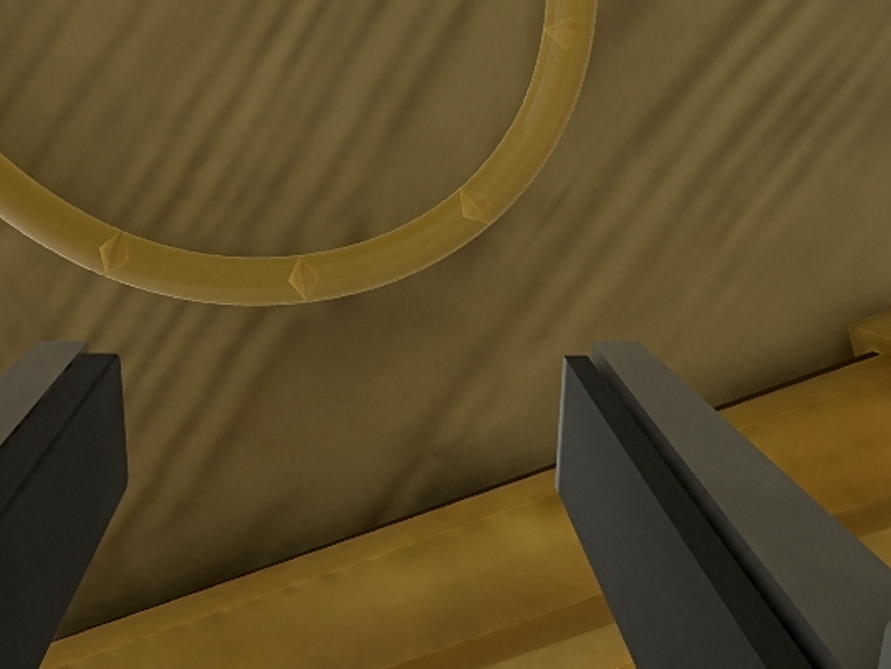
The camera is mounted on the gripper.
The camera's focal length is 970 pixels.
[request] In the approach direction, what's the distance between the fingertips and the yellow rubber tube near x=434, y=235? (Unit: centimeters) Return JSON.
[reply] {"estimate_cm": 9.6}
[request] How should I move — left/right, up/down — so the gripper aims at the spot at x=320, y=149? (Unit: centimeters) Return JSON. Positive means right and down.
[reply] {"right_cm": -0.5, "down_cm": -1.0}
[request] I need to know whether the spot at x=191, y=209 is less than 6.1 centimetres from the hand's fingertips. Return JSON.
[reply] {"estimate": false}
